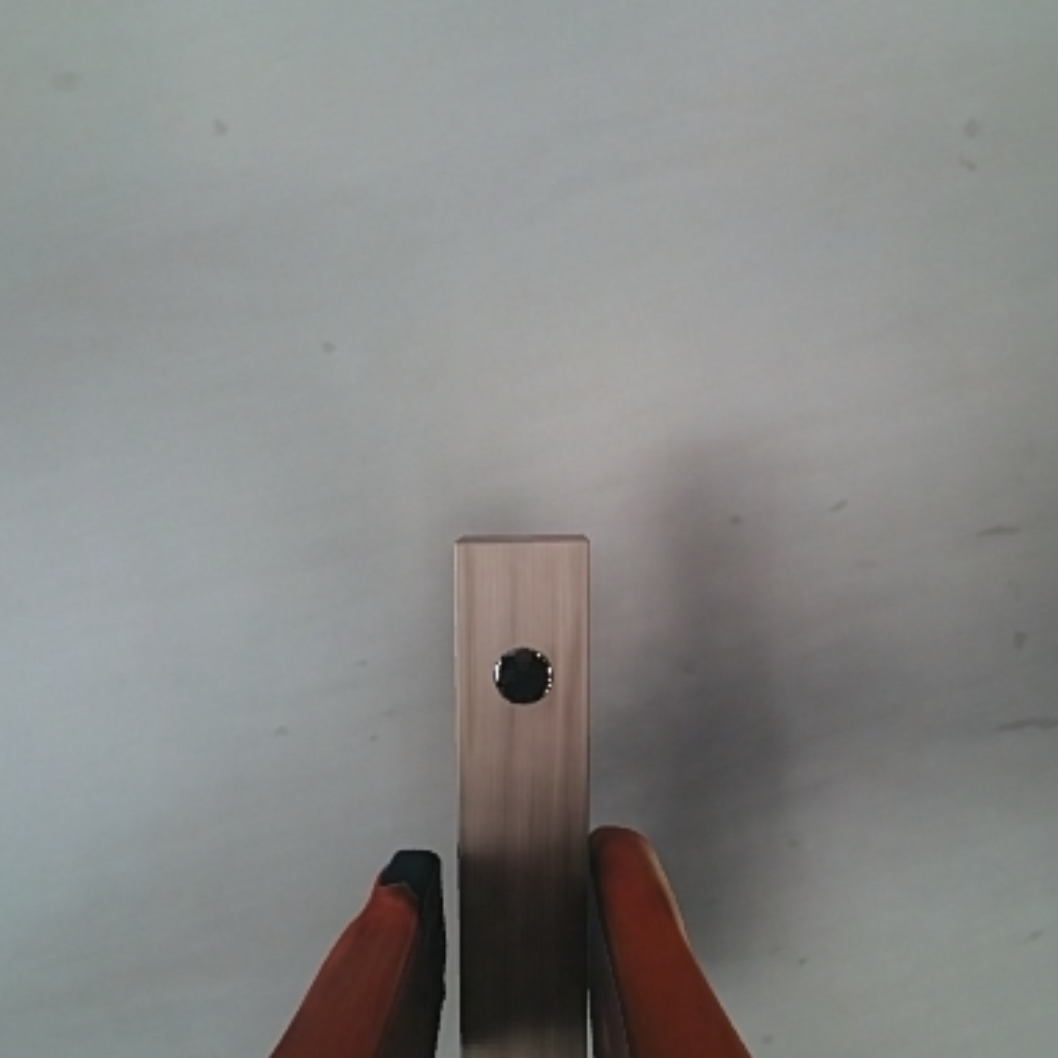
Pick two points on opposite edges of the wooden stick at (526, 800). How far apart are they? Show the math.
Real span: about 1.7 cm
Edges: (457, 800), (589, 800)
Span in the image = 589 - 457 = 132 px
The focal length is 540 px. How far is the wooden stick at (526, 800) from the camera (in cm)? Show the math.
Distance from the camera = focal length * real span / span in the image = 540 * 1.7 / 132 = 7.0 cm
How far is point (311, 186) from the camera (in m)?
0.103
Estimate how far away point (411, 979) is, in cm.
5.8
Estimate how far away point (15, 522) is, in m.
0.105
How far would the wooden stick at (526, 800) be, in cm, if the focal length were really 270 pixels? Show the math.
Distance from the camera = focal length * real span / span in the image = 270 * 1.7 / 132 = 3.5 cm
